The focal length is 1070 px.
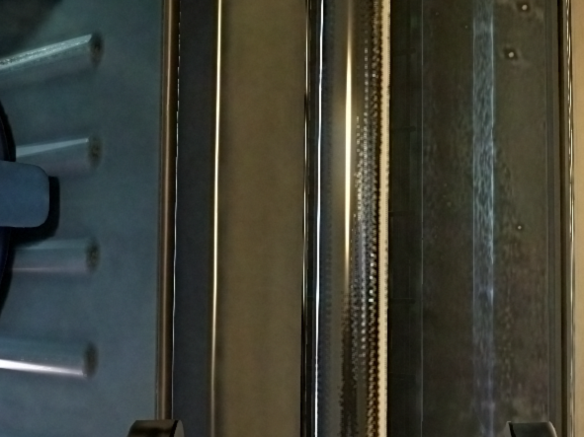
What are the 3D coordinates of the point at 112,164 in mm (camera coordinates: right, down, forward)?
(-48, -14, 291)

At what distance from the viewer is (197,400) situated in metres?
0.264

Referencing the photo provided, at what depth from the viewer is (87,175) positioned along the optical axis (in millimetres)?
299

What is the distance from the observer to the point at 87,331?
296 millimetres

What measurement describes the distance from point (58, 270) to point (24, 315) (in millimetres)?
24

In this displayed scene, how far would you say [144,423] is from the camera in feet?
0.498

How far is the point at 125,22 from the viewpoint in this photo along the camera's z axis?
0.947 ft

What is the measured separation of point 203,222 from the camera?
266mm

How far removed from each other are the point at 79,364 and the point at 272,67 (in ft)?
0.316

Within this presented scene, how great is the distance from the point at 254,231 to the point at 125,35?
0.065 metres

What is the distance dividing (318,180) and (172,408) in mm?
72

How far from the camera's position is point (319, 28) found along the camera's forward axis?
24.8 centimetres

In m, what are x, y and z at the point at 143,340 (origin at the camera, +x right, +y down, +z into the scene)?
(-0.038, 0.031, 0.276)

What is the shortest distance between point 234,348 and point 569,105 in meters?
0.178

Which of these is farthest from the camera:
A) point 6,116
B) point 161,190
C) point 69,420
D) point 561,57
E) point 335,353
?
point 561,57

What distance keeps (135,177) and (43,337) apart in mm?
62

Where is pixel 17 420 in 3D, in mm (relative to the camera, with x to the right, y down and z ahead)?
(-81, 60, 322)

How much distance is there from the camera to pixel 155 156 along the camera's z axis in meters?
0.276

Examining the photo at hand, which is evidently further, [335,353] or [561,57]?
[561,57]

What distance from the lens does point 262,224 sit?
0.898 feet

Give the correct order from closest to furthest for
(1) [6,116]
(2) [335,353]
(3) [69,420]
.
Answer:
(2) [335,353] → (3) [69,420] → (1) [6,116]

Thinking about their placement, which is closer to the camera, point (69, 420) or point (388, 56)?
point (388, 56)

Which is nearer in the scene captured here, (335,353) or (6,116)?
(335,353)
